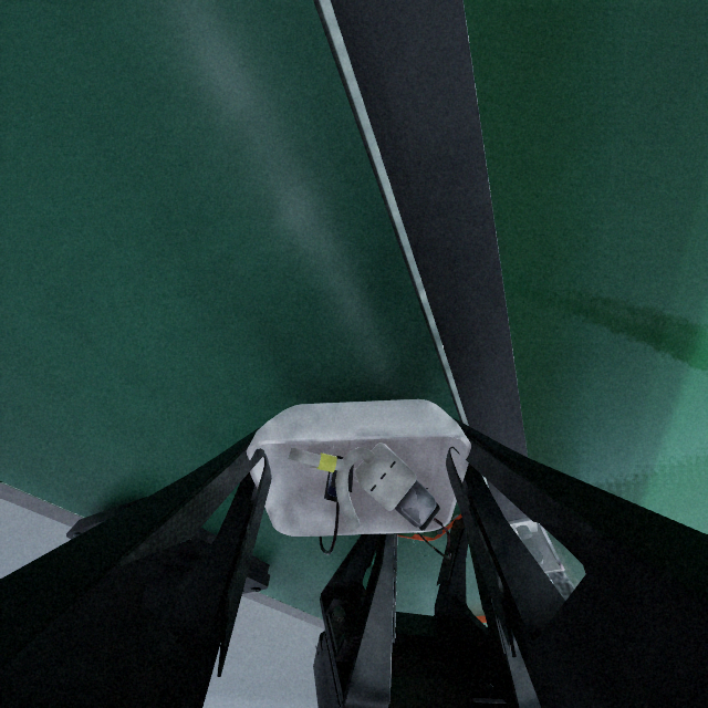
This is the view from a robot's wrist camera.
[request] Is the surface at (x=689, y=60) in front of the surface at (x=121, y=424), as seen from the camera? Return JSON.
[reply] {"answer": true}
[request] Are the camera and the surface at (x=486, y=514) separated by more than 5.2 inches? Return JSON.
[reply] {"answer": false}
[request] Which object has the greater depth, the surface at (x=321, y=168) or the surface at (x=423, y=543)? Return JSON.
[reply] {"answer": "surface at (x=423, y=543)"}
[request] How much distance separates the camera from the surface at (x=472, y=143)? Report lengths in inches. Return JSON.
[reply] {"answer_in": 3.3}
